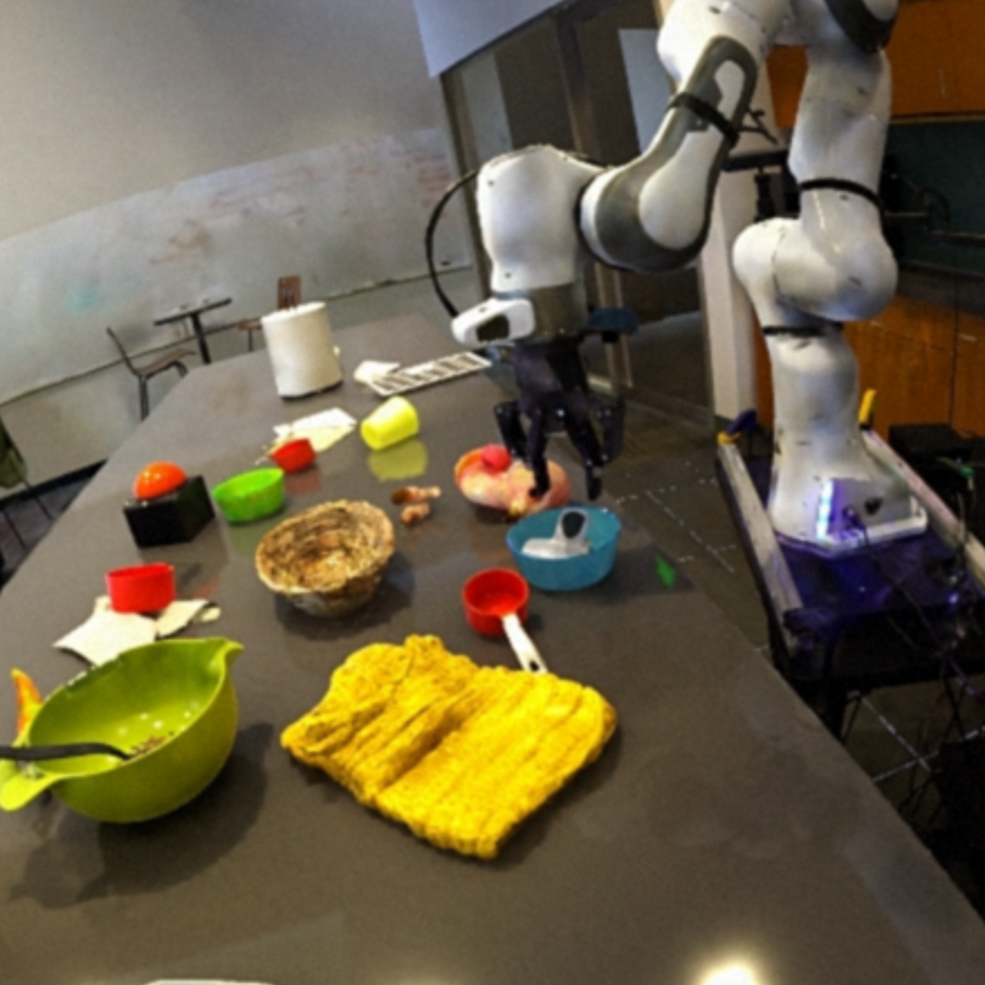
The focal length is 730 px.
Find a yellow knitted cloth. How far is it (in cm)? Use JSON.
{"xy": [494, 748], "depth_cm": 52.3}
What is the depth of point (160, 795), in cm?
49.9
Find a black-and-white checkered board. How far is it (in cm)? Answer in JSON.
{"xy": [393, 380], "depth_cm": 170.6}
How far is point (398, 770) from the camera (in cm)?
52.6
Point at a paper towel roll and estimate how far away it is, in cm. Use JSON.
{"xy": [295, 362], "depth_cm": 177.3}
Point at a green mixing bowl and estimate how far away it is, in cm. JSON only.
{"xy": [153, 703], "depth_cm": 64.9}
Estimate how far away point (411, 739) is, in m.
0.532
